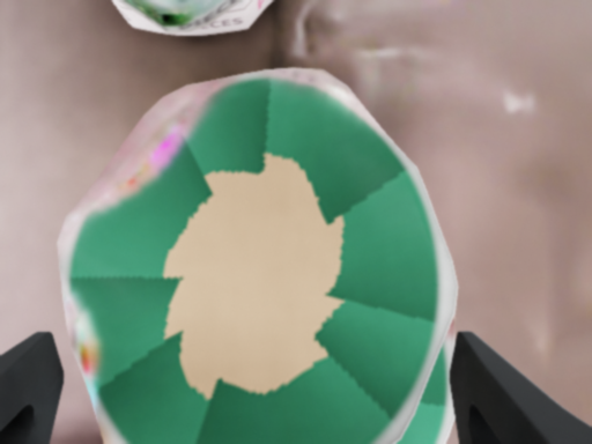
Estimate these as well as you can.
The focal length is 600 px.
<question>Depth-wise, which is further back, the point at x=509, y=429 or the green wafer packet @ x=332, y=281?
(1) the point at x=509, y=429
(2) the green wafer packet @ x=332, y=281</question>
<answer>(2)</answer>
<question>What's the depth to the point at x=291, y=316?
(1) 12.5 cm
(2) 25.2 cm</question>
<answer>(1)</answer>
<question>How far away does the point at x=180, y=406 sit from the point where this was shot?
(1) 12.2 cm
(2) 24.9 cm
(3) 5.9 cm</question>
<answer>(1)</answer>
